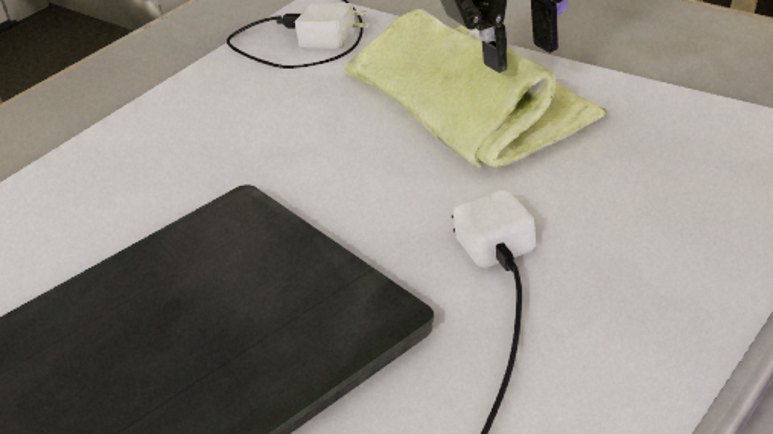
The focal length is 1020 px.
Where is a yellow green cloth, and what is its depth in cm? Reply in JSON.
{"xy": [445, 73], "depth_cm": 82.5}
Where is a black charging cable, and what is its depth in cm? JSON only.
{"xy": [499, 396], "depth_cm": 59.1}
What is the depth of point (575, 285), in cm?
66.5
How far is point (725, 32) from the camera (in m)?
0.92
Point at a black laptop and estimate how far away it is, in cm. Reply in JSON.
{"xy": [57, 413], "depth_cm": 60.0}
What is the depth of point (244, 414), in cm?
58.5
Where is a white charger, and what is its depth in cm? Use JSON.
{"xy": [477, 223], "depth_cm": 68.2}
